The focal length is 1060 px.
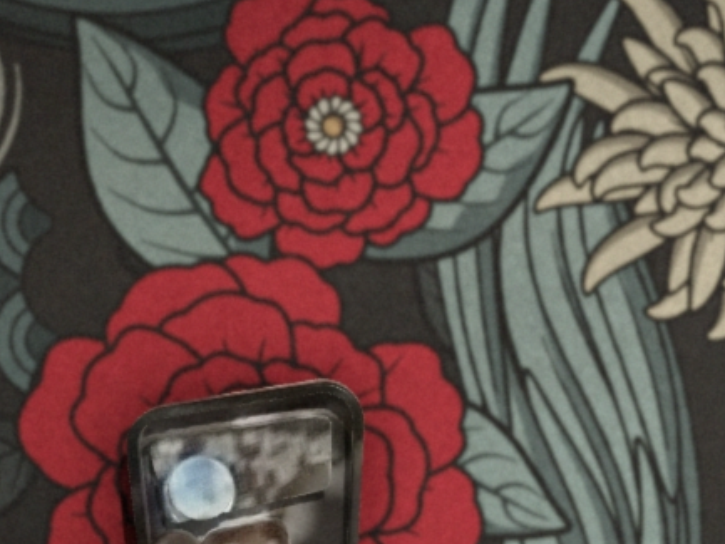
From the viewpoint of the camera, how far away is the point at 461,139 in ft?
0.540

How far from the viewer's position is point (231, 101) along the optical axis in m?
0.163

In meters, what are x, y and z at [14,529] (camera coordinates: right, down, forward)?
(-0.055, 0.040, 0.160)

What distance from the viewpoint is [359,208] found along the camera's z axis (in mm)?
163

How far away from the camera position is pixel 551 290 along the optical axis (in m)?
0.165

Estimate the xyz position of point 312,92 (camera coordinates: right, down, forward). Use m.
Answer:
(-0.008, -0.026, 0.164)

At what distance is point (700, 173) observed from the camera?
166 millimetres

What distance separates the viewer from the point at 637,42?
166 mm

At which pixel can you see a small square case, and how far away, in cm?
(201, 474), 15.3 cm

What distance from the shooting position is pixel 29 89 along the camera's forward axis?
16.2 cm

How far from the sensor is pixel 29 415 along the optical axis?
0.160m
